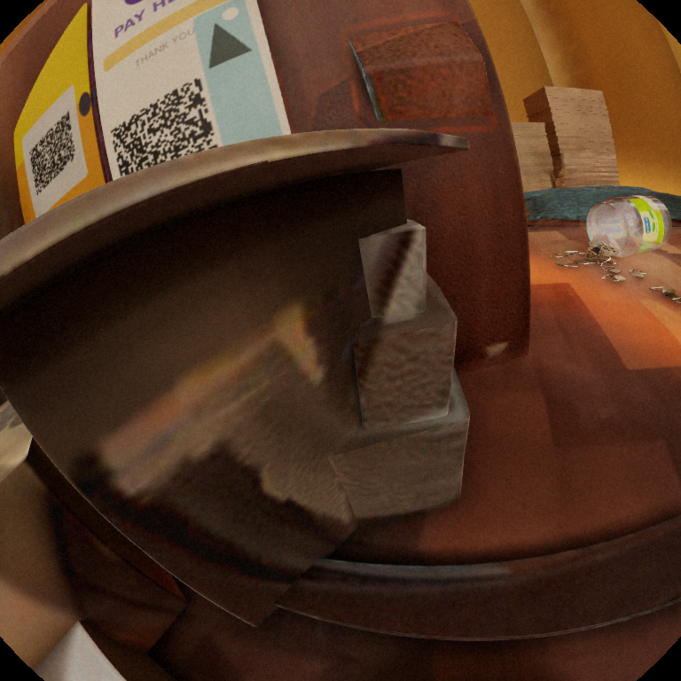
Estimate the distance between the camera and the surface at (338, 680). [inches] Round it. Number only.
2
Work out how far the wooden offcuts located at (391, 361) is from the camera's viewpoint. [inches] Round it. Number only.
3
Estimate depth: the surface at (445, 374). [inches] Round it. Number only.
3
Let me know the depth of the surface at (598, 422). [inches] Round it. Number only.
4
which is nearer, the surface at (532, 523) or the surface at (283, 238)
surface at (283, 238)
